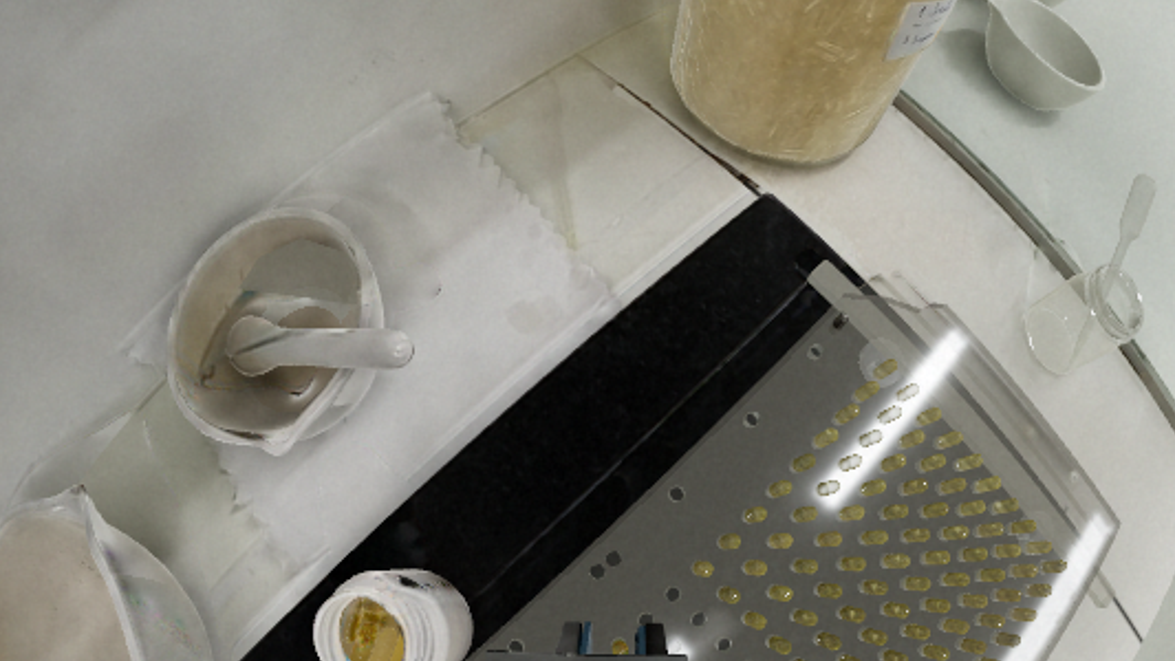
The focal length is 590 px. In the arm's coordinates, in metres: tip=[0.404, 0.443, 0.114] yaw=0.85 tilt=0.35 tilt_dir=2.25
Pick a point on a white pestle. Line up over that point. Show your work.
White pestle: at (356, 347)
Going straight down, the gripper lands at: (610, 630)
Gap right in the image ≈ -0.100 m
Gap up in the image ≈ 0.105 m
Image right, in the arm's axes = (cos(yaw), sin(yaw)) = (cos(0.85), sin(0.85)) = (0.660, 0.751)
Image up, in the arm's axes = (-sin(yaw), cos(yaw)) = (-0.751, 0.660)
Move = gap right × image right + gap up × image up = -0.100 × (0.660, 0.751) + 0.105 × (-0.751, 0.660) = (-0.145, -0.006) m
New position = tip + move = (0.404, 0.443) + (-0.145, -0.006) = (0.259, 0.437) m
Distance to move = √((-0.145)² + (-0.006)²) = 0.145 m
Lined up already (within 0.02 m)? 0.145 ≥ 0.02, so no
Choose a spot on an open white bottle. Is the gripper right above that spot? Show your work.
Open white bottle: at (428, 596)
Going straight down, the gripper lands at: (610, 630)
Gap right in the image ≈ -0.071 m
Gap up in the image ≈ 0.013 m
Image right, in the arm's axes = (cos(yaw), sin(yaw)) = (cos(0.85), sin(0.85)) = (0.660, 0.751)
Image up, in the arm's axes = (-sin(yaw), cos(yaw)) = (-0.751, 0.660)
Move = gap right × image right + gap up × image up = -0.071 × (0.660, 0.751) + 0.013 × (-0.751, 0.660) = (-0.057, -0.045) m
New position = tip + move = (0.404, 0.443) + (-0.057, -0.045) = (0.347, 0.398) m
Distance to move = √((-0.057)² + (-0.045)²) = 0.073 m
Lined up (within 0.02 m)? 0.073 ≥ 0.02, so no
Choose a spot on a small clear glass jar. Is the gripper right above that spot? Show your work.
Small clear glass jar: at (1052, 333)
Going straight down, the gripper lands at: (610, 630)
Gap right in the image ≈ 0.279 m
Gap up in the image ≈ 0.154 m
Image right, in the arm's axes = (cos(yaw), sin(yaw)) = (cos(0.85), sin(0.85)) = (0.660, 0.751)
Image up, in the arm's axes = (-sin(yaw), cos(yaw)) = (-0.751, 0.660)
Move = gap right × image right + gap up × image up = 0.279 × (0.660, 0.751) + 0.154 × (-0.751, 0.660) = (0.068, 0.311) m
New position = tip + move = (0.404, 0.443) + (0.068, 0.311) = (0.472, 0.754) m
Distance to move = √(0.068² + 0.311²) = 0.318 m
Lined up (within 0.02 m)? 0.318 ≥ 0.02, so no
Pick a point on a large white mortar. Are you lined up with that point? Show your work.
Large white mortar: at (100, 611)
Going straight down, the gripper lands at: (610, 630)
Gap right in the image ≈ -0.312 m
Gap up in the image ≈ -0.032 m, ignoring height (the point only appears above the landing spot because of the viewpoint)
Image right, in the arm's axes = (cos(yaw), sin(yaw)) = (cos(0.85), sin(0.85)) = (0.660, 0.751)
Image up, in the arm's axes = (-sin(yaw), cos(yaw)) = (-0.751, 0.660)
Move = gap right × image right + gap up × image up = -0.312 × (0.660, 0.751) + (-0.032) × (-0.751, 0.660) = (-0.182, -0.255) m
New position = tip + move = (0.404, 0.443) + (-0.182, -0.255) = (0.222, 0.188) m
Distance to move = √((-0.182)² + (-0.255)²) = 0.313 m
Lined up (within 0.02 m)? 0.313 ≥ 0.02, so no
